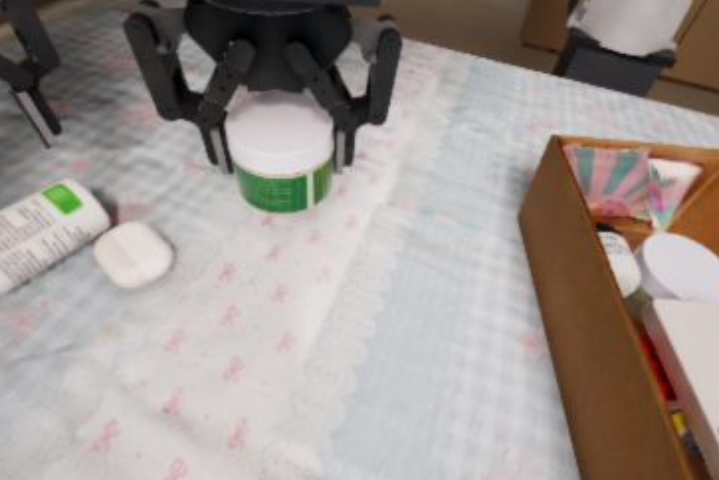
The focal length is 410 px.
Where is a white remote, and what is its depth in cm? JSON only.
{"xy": [710, 369], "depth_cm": 23.5}
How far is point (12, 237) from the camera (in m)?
0.272
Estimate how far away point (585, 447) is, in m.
0.245
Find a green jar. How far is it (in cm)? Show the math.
Location: (280, 201)
Opposite edges: (237, 183), (332, 182)
Apparent size = √((332 − 237)² + (183 − 182)²) = 95 px
Real size ≈ 6.1 cm
Depth = focal length × real size / apparent size = 410 × 6.1 / 95 = 26.3 cm
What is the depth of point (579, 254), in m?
0.268
